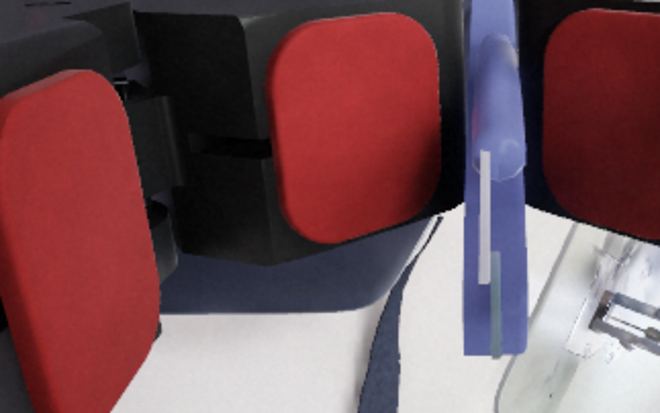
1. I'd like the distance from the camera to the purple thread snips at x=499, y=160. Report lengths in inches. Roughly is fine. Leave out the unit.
4
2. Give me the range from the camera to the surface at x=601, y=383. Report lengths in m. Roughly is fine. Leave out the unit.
0.49
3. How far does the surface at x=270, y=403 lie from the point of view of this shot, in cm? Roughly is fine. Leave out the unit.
30
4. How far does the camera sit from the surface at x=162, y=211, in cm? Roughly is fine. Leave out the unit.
13
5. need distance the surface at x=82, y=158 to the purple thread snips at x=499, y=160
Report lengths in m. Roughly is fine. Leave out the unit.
0.05
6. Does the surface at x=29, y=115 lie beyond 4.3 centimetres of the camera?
yes
